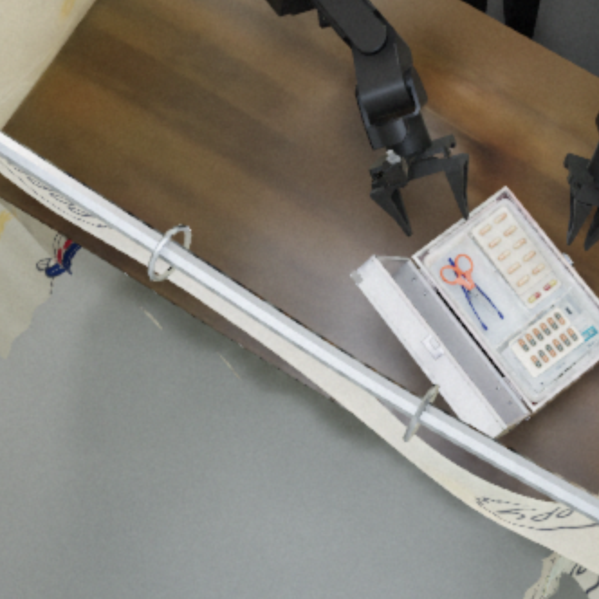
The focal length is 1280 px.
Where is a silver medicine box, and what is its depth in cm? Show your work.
Pixel: (444, 332)
Endpoints: (436, 236), (558, 394)
Size in pixels = √((558 - 436)² + (394 - 236)²) = 200 px
Physical size ≈ 25.8 cm
Depth = focal length · physical size / size in pixels = 1280 · 25.8 / 200 = 165.1 cm
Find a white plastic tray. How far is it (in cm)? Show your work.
Pixel: (489, 278)
Endpoints: (463, 227), (577, 371)
Size in pixels = √((577 - 463)² + (371 - 227)²) = 184 px
Physical size ≈ 23.8 cm
Depth = focal length · physical size / size in pixels = 1280 · 23.8 / 184 = 165.6 cm
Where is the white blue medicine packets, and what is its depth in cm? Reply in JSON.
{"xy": [581, 325], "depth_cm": 167.2}
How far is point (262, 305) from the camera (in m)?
0.76
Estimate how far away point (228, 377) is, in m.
2.48
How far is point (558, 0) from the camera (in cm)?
243.5
